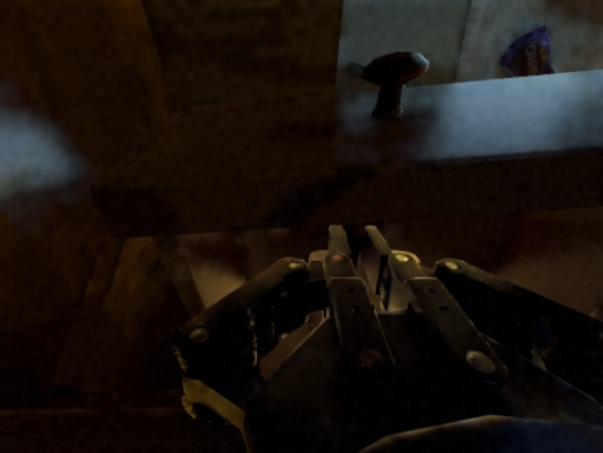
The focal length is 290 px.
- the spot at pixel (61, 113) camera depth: 21 cm
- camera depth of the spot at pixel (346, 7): 32 cm
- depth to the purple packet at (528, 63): 34 cm
